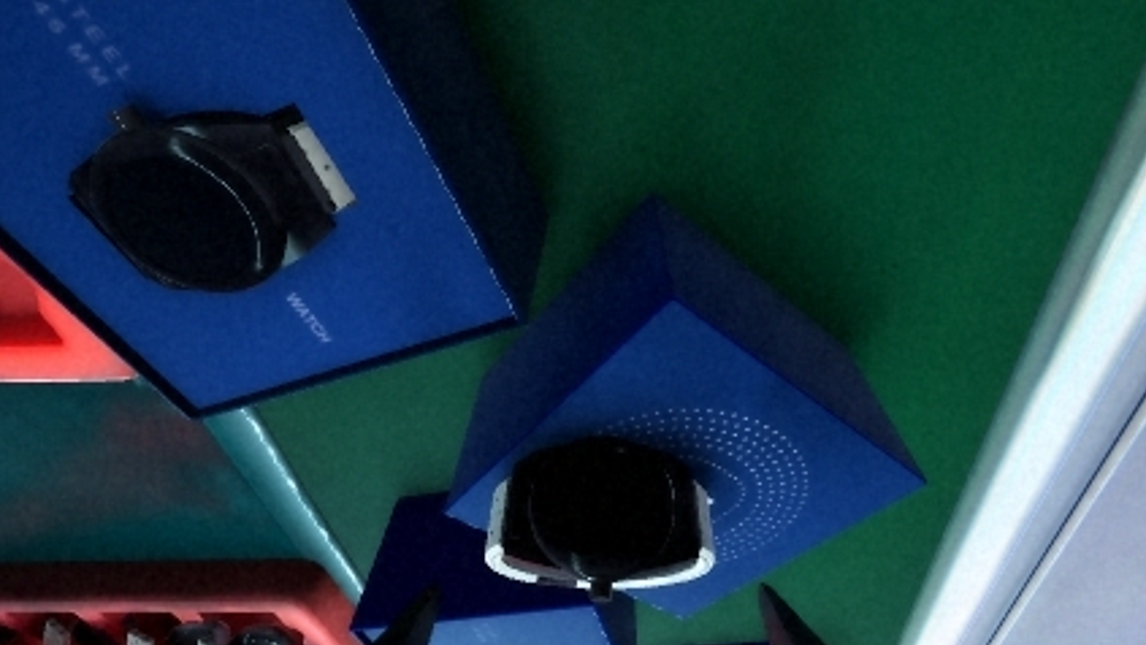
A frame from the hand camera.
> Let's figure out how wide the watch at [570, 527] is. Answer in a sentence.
It's about 4.6 cm across.
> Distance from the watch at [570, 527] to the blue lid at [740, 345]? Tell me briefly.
About 7.1 cm apart.
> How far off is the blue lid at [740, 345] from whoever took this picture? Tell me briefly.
15.5 cm, roughly.
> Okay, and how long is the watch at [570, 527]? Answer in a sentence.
My estimate is 6.8 cm.
